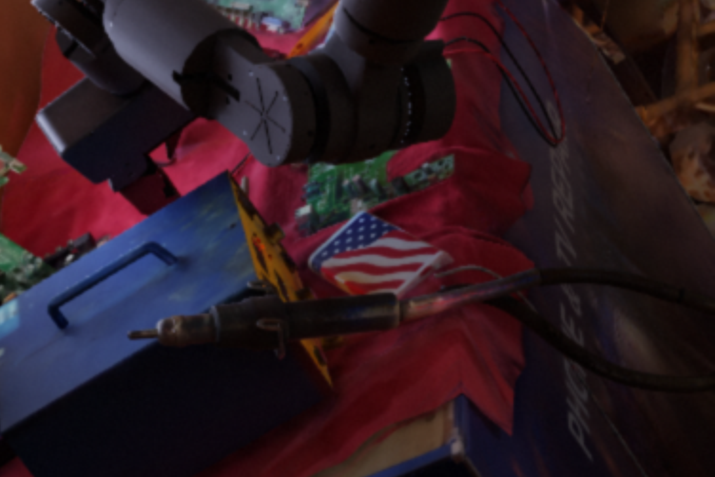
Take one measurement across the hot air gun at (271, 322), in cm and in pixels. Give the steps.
Physical size ≈ 21.9 cm
Opposite edges: (127, 334), (399, 312)
Apparent size = √((399 - 127)² + (334 - 312)²) = 273 px
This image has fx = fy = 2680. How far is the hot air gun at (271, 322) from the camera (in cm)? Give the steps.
Distance = focal length · physical size / apparent size = 2680 · 21.9 / 273 = 215.0 cm
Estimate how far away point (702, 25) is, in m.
3.47
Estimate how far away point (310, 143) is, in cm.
188.2
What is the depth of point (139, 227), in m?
2.33
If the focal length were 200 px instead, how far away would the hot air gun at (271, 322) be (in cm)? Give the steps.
Distance = focal length · physical size / apparent size = 200 · 21.9 / 273 = 16.0 cm
